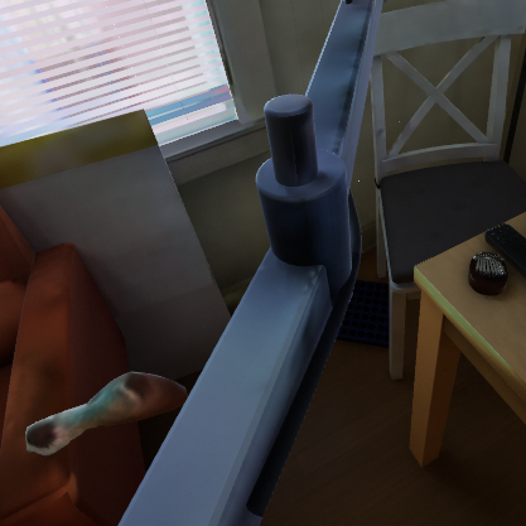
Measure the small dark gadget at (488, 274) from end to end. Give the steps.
Actual size ≈ 6.5 cm
Endpoints: (488, 252), (488, 296)
Size in pixels = 296 - 252 = 44 px
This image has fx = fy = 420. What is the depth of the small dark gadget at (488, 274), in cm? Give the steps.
Depth = focal length × actual size / size in pixels = 420 × 6.5 / 44 = 62.0 cm
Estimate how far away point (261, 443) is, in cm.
8.3
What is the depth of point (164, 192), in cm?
100.7
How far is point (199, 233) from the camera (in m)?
1.29
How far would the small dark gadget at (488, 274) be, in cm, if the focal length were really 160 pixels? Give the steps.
Depth = focal length × actual size / size in pixels = 160 × 6.5 / 44 = 23.6 cm
